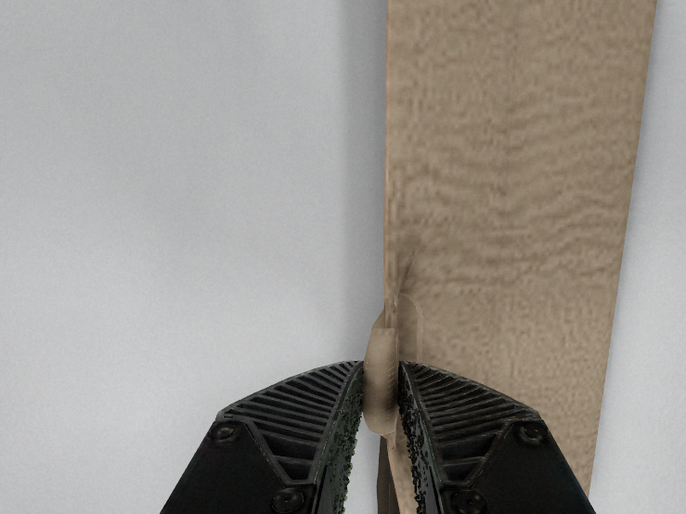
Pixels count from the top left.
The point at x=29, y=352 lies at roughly 0.194 meters from the camera.
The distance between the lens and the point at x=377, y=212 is 0.171 meters.
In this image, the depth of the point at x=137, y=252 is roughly 0.182 meters.
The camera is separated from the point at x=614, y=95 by 0.147 meters.
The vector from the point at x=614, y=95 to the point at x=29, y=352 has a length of 0.225 meters.
